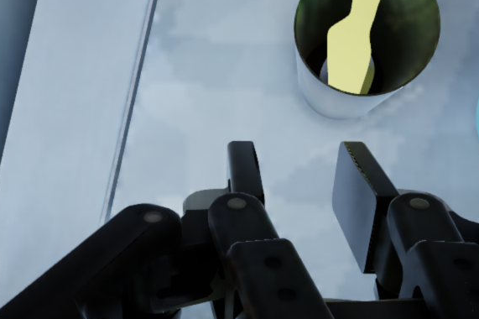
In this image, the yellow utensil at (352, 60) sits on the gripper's right.
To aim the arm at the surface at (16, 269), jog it one hundred fifty-six millimetres to the left and one hundred sixty-nine millimetres down.
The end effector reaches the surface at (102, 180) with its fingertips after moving ninety-three millimetres to the left, one hundred thirteen millimetres down and two hundred thirty-two millimetres forward.
